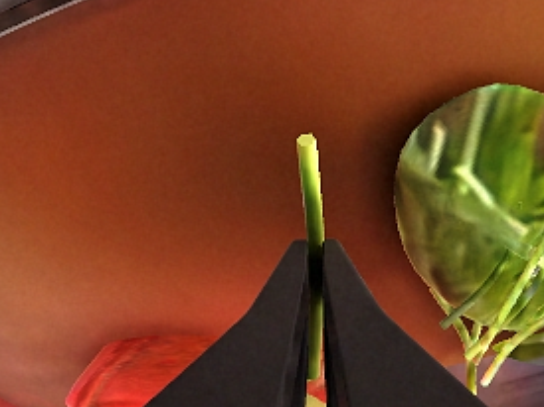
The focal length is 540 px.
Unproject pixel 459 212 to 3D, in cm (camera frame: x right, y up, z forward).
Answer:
(5.8, -0.4, 16.0)

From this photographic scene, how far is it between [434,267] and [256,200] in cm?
6.3

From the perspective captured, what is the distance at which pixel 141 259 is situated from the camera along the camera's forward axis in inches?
7.85

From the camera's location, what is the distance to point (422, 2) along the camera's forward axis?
0.449ft

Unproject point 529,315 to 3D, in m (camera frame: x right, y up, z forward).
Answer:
(0.096, -0.044, 0.185)

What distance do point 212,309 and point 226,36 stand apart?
0.365ft

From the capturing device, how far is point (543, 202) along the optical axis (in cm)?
15.6

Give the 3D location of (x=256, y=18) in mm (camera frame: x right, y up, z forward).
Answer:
(-5, 51, 143)

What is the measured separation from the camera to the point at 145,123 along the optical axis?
0.165 metres

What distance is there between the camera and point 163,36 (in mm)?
148

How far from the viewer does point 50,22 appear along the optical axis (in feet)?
0.483

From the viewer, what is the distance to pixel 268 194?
178 millimetres

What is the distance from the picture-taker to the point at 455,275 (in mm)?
174

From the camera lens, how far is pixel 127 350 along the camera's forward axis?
219mm
